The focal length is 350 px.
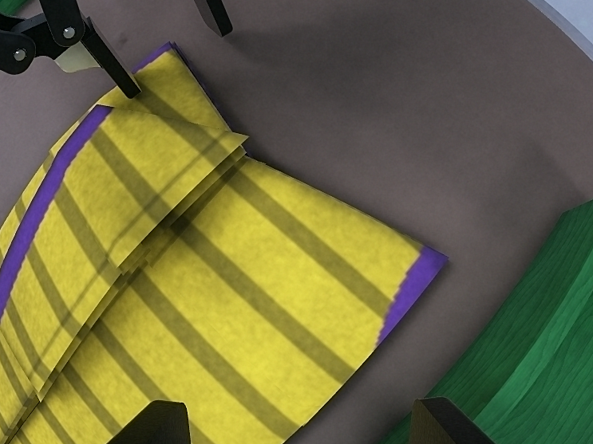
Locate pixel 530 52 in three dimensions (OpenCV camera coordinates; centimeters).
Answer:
(12.2, -9.2, 14.4)

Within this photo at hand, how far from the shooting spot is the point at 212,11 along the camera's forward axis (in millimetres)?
124

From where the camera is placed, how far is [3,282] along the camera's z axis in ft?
0.38

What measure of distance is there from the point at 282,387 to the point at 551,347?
8.6cm

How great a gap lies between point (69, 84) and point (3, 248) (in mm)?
94

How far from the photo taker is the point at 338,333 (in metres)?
0.11

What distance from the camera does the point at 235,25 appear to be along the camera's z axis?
0.16 meters

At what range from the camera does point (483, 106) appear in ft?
0.45

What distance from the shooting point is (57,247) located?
0.11 meters

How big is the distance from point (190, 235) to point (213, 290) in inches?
0.85

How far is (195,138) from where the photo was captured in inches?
4.48

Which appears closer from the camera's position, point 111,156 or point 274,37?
point 111,156

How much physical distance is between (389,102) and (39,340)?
169 mm

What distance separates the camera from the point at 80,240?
0.360ft

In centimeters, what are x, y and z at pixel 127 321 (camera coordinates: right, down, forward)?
(-6.3, 3.6, 11.7)

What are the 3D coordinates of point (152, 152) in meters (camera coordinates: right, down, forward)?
(-0.050, -0.024, 0.115)

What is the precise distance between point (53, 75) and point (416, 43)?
0.20m

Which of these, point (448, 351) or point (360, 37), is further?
point (360, 37)

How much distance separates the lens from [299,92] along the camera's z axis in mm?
144

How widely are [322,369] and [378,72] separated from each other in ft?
0.41

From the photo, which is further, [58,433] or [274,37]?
[274,37]
